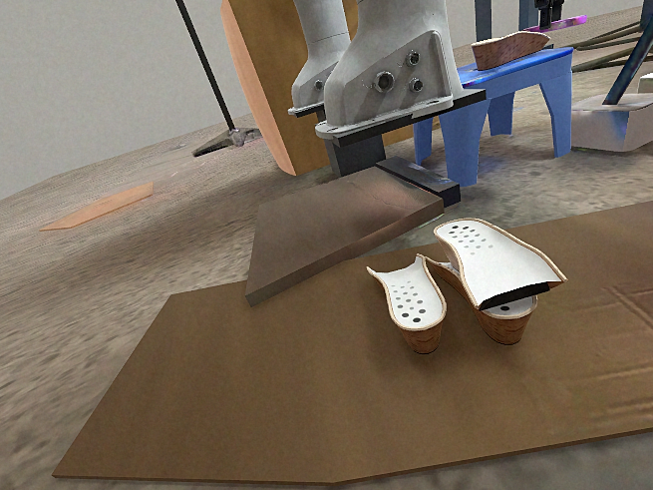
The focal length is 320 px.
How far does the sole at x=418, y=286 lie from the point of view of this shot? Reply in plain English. 36.8cm or so.
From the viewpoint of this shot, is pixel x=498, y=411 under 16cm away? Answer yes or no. no
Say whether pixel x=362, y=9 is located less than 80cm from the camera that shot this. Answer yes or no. yes
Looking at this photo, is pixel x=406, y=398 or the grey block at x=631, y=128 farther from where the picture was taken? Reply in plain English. My answer is the grey block at x=631, y=128.
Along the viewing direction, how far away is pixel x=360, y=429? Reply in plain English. About 28.5cm.
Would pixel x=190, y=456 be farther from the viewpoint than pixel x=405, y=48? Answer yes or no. no
